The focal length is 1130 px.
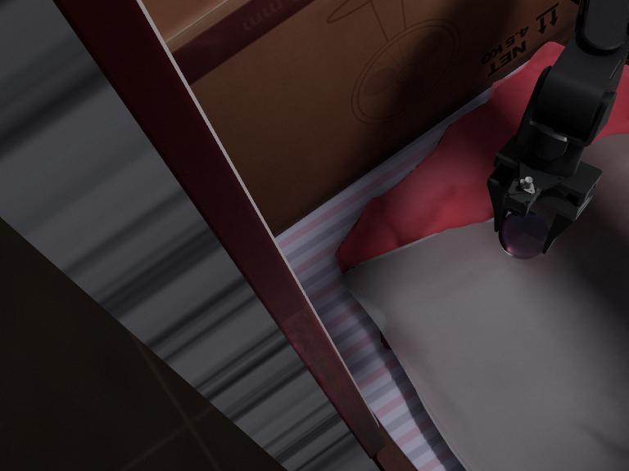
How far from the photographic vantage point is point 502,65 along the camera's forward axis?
5.481 feet

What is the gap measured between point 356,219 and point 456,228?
0.487 ft

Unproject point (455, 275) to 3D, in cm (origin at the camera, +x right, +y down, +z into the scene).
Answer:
(19.4, 5.4, 155.3)

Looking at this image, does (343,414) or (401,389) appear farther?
(401,389)

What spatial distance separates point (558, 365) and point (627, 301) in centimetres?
12.8

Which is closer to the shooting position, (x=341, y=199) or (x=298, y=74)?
(x=298, y=74)

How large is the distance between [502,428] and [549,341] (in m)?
0.13

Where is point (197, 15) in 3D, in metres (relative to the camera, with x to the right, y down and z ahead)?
(-0.126, -0.238, 1.226)

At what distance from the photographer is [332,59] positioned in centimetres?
141.8

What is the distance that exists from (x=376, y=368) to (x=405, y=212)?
229 millimetres

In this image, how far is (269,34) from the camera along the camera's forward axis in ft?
4.29

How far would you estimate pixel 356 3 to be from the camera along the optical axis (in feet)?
4.47

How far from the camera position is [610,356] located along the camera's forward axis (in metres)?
1.48

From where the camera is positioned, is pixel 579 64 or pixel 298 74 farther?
pixel 298 74

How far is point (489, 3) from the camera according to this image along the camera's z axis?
153.0 centimetres

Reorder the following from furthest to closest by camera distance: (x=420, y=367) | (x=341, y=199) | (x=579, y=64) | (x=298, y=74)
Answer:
1. (x=341, y=199)
2. (x=420, y=367)
3. (x=298, y=74)
4. (x=579, y=64)

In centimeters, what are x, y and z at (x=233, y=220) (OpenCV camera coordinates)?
(-5.4, -1.0, 75.9)

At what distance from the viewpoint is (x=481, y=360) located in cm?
150.6

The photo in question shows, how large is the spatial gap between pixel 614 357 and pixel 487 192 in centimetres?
29.2

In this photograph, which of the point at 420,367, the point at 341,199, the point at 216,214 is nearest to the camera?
the point at 216,214

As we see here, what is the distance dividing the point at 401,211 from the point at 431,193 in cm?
5.0

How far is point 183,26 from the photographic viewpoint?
4.016 feet

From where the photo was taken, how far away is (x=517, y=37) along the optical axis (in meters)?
1.64
